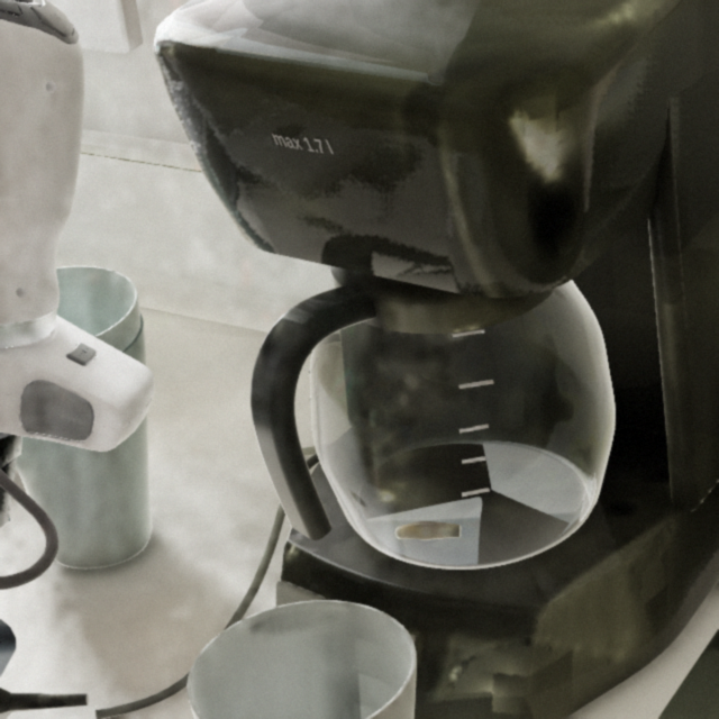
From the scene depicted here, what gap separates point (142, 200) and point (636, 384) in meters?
0.421

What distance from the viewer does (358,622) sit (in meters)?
0.880

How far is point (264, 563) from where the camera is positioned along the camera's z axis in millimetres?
1087

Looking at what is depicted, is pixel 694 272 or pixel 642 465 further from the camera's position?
pixel 642 465

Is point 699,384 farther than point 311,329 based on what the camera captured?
Yes

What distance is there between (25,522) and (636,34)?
0.482 meters

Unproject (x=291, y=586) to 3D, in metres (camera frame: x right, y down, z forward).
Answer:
(-0.032, 0.108, 1.033)

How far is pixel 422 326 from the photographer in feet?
3.104

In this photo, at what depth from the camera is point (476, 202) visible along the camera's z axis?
858mm

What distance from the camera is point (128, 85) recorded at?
1.359m

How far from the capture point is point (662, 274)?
971 millimetres

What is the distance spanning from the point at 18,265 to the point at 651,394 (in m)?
0.348

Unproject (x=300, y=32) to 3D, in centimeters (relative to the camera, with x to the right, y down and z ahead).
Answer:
(-2.4, -13.4, 88.8)

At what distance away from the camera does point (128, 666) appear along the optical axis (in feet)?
3.508

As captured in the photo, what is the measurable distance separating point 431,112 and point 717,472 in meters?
0.297

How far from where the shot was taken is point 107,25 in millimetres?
1320

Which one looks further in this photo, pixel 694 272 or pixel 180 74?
pixel 694 272

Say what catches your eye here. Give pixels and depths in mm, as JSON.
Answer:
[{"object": "coffee jug", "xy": [447, 437], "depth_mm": 954}]
